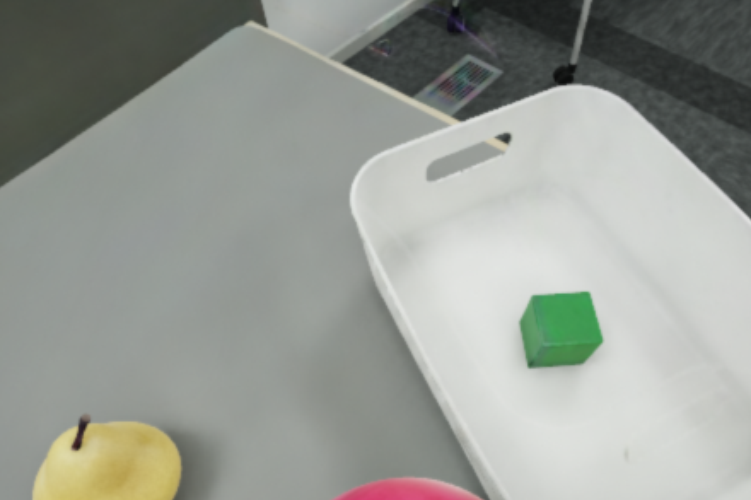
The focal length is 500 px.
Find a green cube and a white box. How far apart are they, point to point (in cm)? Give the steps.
Green cube: at (558, 342), depth ≈ 31.1 cm
White box: at (681, 360), depth ≈ 34.9 cm
Gap in the image plane ≈ 10.0 cm
Depth gap = 34.9 - 31.1 = 3.8 cm
Total distance = sqrt(gap in the image plane^2 + depth gap^2) = sqrt(10.0^2 + 3.8^2) = 10.7 cm
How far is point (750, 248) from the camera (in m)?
0.29
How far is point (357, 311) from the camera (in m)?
0.37
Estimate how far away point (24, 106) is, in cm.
56.0
